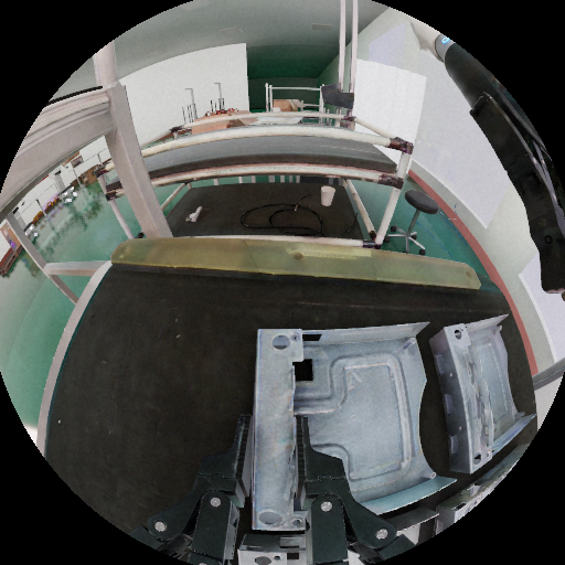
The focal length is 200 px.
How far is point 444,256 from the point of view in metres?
1.37

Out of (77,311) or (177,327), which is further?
(77,311)

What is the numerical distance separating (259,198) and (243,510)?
1.13 meters

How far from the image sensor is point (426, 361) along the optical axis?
0.12 meters

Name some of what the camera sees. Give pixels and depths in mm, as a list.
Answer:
- silver metal accessory (369,430): 89 mm

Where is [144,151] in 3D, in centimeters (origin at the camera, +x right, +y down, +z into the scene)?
(-42.2, -39.8, 42.9)

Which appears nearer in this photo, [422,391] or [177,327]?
[422,391]

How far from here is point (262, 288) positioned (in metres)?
0.16

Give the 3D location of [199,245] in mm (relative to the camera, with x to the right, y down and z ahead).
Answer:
(-80, -35, 182)

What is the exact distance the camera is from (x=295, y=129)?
405 mm

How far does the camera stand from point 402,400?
0.10 metres

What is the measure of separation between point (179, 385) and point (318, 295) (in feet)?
0.41

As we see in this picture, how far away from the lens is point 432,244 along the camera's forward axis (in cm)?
146.9

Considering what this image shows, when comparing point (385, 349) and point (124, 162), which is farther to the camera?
point (124, 162)

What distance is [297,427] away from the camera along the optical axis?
7.2 cm

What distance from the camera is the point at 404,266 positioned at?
16.6 cm

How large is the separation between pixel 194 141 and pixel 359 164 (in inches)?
17.82

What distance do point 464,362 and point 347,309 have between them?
0.10 m
